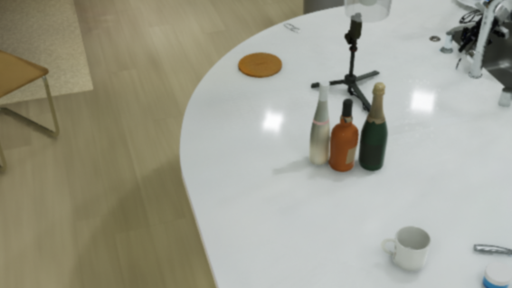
Which is nearer in depth, the dark wine bottle @ column 376, row 123 or the round trivet?
dark wine bottle

What's the actual width of the white mug? (in feet) Digits only.
0.4

Along the viewing direction, how far away is the amber liquor bottle @ column 340, row 136? (in feet) Digits only.
7.0

Identify whichever of the white mug and the black tripod lies farther from the camera.
black tripod

